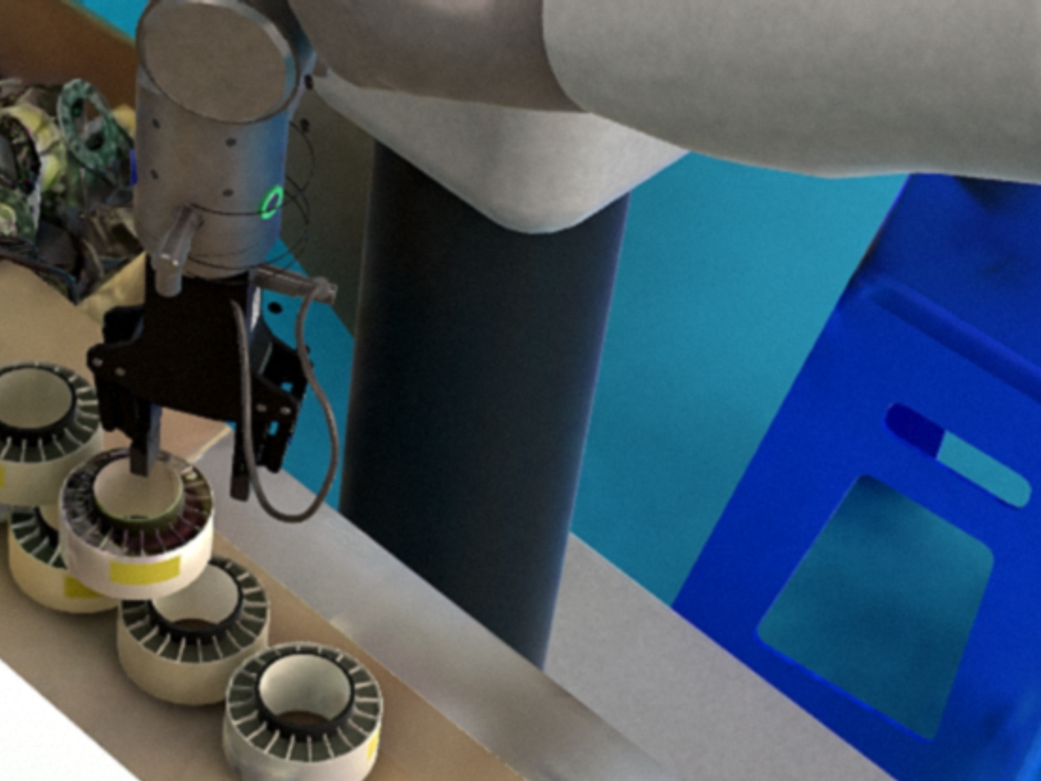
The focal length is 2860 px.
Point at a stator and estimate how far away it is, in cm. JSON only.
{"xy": [278, 742], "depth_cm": 120.5}
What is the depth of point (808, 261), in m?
2.622
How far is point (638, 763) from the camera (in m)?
1.250
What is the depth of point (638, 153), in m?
1.311
